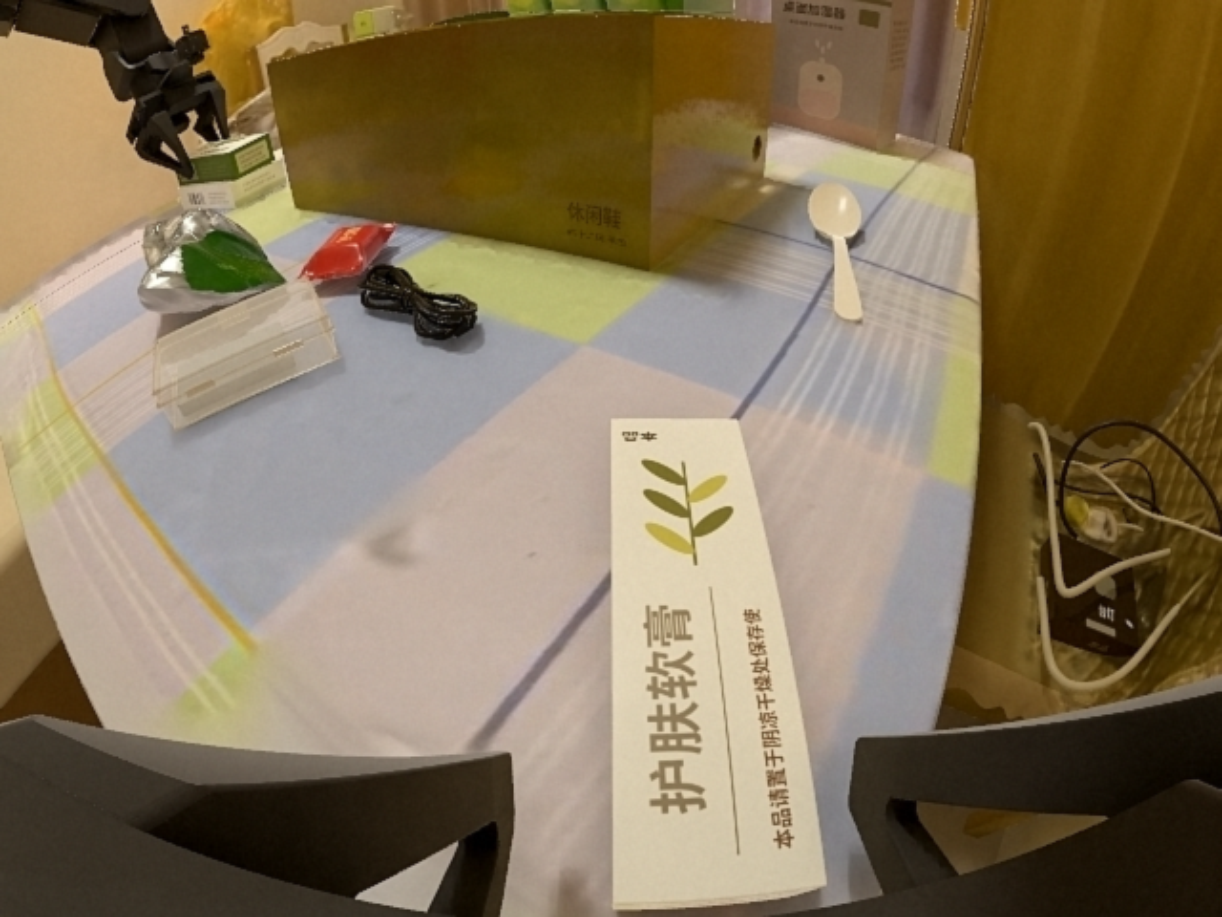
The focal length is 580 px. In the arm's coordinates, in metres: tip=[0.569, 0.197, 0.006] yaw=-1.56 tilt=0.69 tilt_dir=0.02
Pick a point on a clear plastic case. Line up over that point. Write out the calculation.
Clear plastic case: at (197, 360)
Spot straight below the gripper: (684, 795)
Offset right in the picture: about -0.187 m
Offset up in the picture: about 0.149 m
Picture right, in the arm's axes = (cos(yaw), sin(yaw)) = (cos(-1.56), sin(-1.56)) = (0.011, -1.000)
Picture up, in the arm's axes = (-sin(yaw), cos(yaw)) = (1.000, 0.011)
Move = offset right * picture right + offset up * picture up = -0.187 * (0.011, -1.000) + 0.149 * (1.000, 0.011) = (0.147, 0.189) m
New position = tip + move = (0.569, 0.197) + (0.147, 0.189) = (0.716, 0.386) m
Length of the move = sqrt(0.147^2 + 0.189^2) = 0.239 m
Lined up to begin with (within 0.02 m)? 0.239 >= 0.02, so no
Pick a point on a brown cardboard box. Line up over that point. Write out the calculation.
Brown cardboard box: at (428, 128)
Spot straight below the gripper: (684, 795)
Offset right in the picture: about -0.122 m
Offset up in the picture: about 0.332 m
Picture right, in the arm's axes = (cos(yaw), sin(yaw)) = (cos(-1.56), sin(-1.56)) = (0.011, -1.000)
Picture up, in the arm's axes = (-sin(yaw), cos(yaw)) = (1.000, 0.011)
Move = offset right * picture right + offset up * picture up = -0.122 * (0.011, -1.000) + 0.332 * (1.000, 0.011) = (0.331, 0.126) m
New position = tip + move = (0.569, 0.197) + (0.331, 0.126) = (0.900, 0.323) m
Length of the move = sqrt(0.331^2 + 0.126^2) = 0.354 m
Lined up to begin with (within 0.02 m)? 0.354 >= 0.02, so no
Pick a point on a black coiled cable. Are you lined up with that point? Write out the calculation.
Black coiled cable: at (390, 289)
Spot straight below the gripper: (684, 795)
Offset right in the picture: about -0.119 m
Offset up in the picture: about 0.217 m
Picture right, in the arm's axes = (cos(yaw), sin(yaw)) = (cos(-1.56), sin(-1.56)) = (0.011, -1.000)
Picture up, in the arm's axes = (-sin(yaw), cos(yaw)) = (1.000, 0.011)
Move = offset right * picture right + offset up * picture up = -0.119 * (0.011, -1.000) + 0.217 * (1.000, 0.011) = (0.216, 0.121) m
New position = tip + move = (0.569, 0.197) + (0.216, 0.121) = (0.785, 0.318) m
Length of the move = sqrt(0.216^2 + 0.121^2) = 0.248 m
Lined up (within 0.02 m)? 0.248 >= 0.02, so no
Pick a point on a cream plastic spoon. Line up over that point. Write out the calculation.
Cream plastic spoon: at (837, 224)
Spot straight below the gripper: (684, 795)
Offset right in the picture: about 0.136 m
Offset up in the picture: about 0.327 m
Picture right, in the arm's axes = (cos(yaw), sin(yaw)) = (cos(-1.56), sin(-1.56)) = (0.011, -1.000)
Picture up, in the arm's axes = (-sin(yaw), cos(yaw)) = (1.000, 0.011)
Move = offset right * picture right + offset up * picture up = 0.136 * (0.011, -1.000) + 0.327 * (1.000, 0.011) = (0.328, -0.132) m
New position = tip + move = (0.569, 0.197) + (0.328, -0.132) = (0.897, 0.065) m
Length of the move = sqrt(0.328^2 + (-0.132)^2) = 0.354 m
Lined up to begin with (within 0.02 m)? 0.354 >= 0.02, so no
